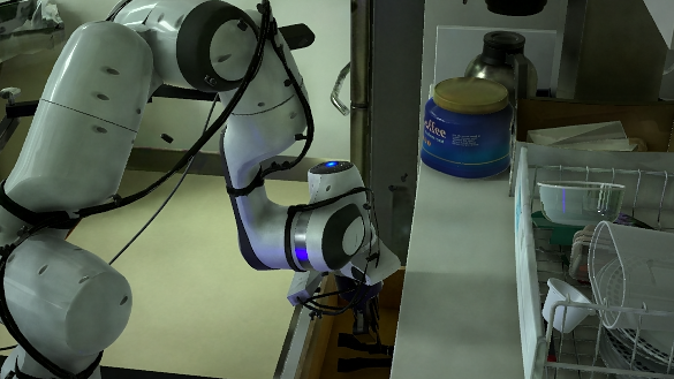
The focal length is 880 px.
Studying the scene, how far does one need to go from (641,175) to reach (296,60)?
1903 mm

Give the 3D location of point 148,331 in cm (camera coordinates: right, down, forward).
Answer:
(-57.6, 43.2, 267.1)

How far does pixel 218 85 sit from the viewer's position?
3.208ft

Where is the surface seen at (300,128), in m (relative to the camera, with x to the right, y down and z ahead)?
(-0.048, -0.080, 1.147)

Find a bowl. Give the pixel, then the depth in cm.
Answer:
[607,198], 143.8 cm

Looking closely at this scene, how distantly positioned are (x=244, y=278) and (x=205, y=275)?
0.133m

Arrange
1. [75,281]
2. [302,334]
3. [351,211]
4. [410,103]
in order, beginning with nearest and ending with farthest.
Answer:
[75,281]
[351,211]
[302,334]
[410,103]

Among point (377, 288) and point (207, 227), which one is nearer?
point (377, 288)

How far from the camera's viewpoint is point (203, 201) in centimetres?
337.1

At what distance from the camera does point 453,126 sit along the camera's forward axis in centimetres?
168.2

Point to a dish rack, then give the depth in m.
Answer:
(525, 267), 1.259 m

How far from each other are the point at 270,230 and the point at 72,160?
0.414m

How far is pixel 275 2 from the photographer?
3.166m

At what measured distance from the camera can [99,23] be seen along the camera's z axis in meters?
0.950

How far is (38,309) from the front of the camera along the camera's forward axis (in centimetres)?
89.0

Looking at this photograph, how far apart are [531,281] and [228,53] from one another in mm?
531

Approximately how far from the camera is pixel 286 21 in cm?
319.4

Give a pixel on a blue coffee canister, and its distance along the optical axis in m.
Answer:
[455,141], 1.699 m

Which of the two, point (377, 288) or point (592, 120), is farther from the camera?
point (592, 120)

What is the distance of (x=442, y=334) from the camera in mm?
1309
